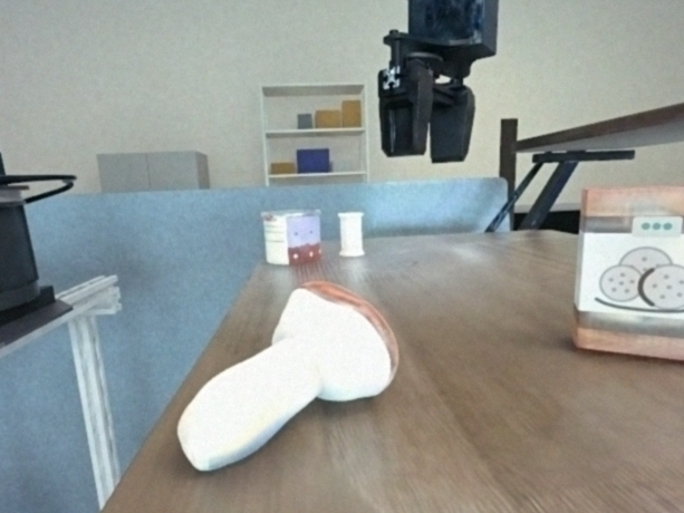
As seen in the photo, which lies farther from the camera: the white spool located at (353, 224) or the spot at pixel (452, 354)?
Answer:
Comparing how far the white spool located at (353, 224) and the spot at pixel (452, 354) are from the camera, the farther is the white spool located at (353, 224).
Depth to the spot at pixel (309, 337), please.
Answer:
Measured from the camera, the spot at pixel (309, 337) is 132 millimeters away.
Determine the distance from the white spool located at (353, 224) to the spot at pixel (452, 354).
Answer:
The white spool located at (353, 224) and the spot at pixel (452, 354) sit about 276 millimeters from each other.
